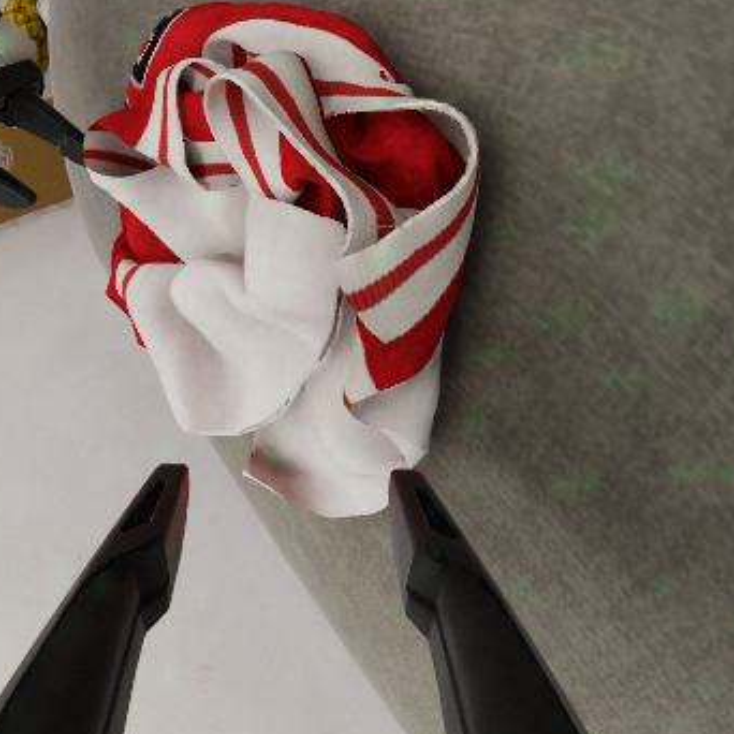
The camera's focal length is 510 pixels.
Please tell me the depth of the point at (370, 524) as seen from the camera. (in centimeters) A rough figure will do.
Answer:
The camera is 18 cm from the point at (370, 524).
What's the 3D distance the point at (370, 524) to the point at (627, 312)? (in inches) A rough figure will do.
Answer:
I get 5 in.
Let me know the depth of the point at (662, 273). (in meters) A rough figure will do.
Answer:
About 0.08 m from the camera.
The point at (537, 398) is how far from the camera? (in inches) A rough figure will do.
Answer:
Looks like 4 in.
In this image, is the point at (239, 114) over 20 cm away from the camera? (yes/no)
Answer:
no
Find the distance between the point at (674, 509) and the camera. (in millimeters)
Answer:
82 mm, roughly.
